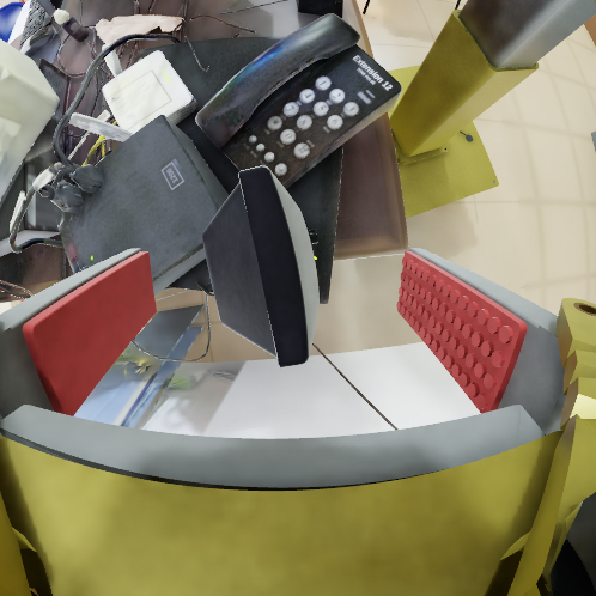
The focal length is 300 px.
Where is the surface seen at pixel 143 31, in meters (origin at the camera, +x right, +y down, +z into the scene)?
(-0.294, -0.498, 0.357)

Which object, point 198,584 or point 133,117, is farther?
point 133,117

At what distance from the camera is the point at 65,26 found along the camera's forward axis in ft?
0.998

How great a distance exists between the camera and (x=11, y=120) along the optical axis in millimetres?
235

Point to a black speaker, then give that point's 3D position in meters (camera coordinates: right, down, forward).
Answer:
(284, 267), at (-0.006, -0.013, 0.125)

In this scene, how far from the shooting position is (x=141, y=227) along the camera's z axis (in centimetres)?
25.3

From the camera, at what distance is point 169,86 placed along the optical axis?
0.915 feet

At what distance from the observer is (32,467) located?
15 millimetres

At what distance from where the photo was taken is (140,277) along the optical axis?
83 millimetres

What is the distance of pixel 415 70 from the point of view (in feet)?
2.555

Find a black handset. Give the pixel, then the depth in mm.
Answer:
[223, 125], 268 mm

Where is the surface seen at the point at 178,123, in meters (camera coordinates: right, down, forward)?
(-0.149, -0.215, 0.313)

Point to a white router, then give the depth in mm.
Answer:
[150,85], 276 mm

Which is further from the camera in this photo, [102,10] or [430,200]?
[430,200]

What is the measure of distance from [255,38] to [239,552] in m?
0.453

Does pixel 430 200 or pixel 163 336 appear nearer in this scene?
pixel 430 200

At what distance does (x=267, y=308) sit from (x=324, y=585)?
119 mm

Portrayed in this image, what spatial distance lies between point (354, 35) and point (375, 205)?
0.238m

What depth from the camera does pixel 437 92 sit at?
49.1 cm

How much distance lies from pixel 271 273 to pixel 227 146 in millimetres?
238
